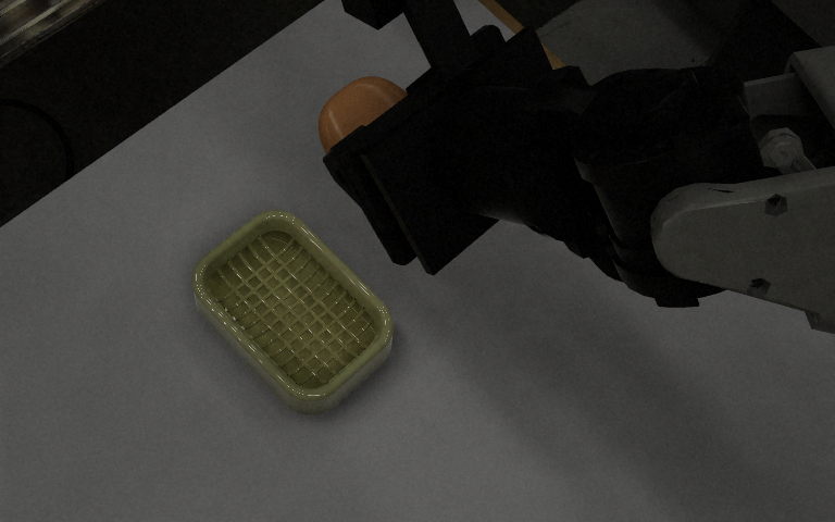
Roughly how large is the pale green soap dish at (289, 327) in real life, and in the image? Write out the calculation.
Real span: about 12.8 cm
Edges: (225, 239), (361, 382)
Span in pixels = sqrt((361 - 225)^2 + (382 - 239)^2) = 197 px
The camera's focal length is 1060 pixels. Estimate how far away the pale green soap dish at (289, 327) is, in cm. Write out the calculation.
Depth = focal length * real span / span in pixels = 1060 * 12.8 / 197 = 68.9 cm
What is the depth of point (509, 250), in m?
0.738
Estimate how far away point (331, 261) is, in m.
0.687
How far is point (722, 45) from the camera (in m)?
1.054
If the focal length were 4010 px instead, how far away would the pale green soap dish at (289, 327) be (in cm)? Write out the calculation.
Depth = focal length * real span / span in pixels = 4010 * 12.8 / 197 = 260.5 cm
